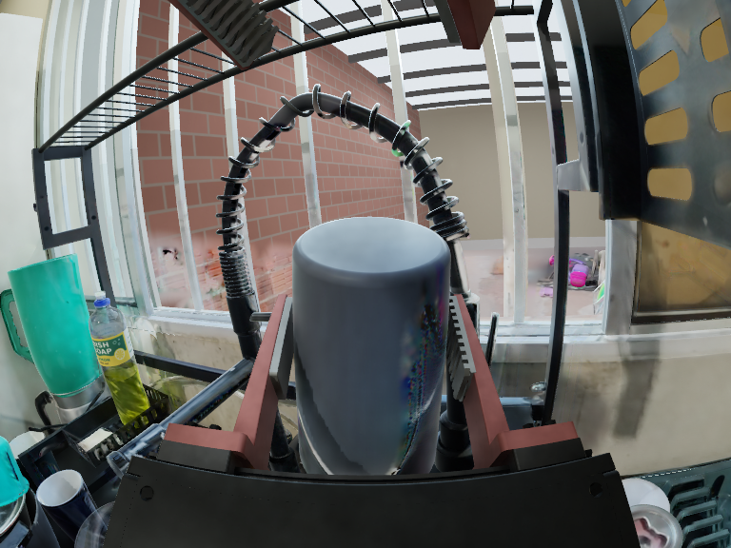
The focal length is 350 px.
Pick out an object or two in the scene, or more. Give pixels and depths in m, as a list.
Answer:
- grey-blue cup (371, 303): 0.107 m
- black tube (251, 348): 0.336 m
- large turquoise container (65, 312): 0.447 m
- dark blue cup (60, 497): 0.294 m
- dish soap bottle (108, 324): 0.402 m

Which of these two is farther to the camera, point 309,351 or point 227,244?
point 227,244

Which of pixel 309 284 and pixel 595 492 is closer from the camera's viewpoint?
pixel 595 492

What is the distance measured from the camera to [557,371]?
0.284m

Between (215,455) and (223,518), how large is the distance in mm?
20

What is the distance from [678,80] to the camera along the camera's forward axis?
0.093m

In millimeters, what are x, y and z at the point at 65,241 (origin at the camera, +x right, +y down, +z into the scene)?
(-465, -51, 408)

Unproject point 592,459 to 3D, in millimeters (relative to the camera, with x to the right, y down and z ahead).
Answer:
(64, 52, 75)

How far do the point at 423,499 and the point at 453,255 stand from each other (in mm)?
189

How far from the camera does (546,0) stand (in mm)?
177

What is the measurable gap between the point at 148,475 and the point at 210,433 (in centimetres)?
2.3

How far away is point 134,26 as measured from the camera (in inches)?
18.76

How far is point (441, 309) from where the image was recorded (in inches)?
4.79

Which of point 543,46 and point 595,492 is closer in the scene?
point 595,492

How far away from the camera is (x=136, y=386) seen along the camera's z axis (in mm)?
446

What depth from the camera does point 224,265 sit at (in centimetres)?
31.3

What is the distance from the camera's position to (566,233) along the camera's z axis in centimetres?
25.5

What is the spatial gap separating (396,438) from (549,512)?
7.7 centimetres
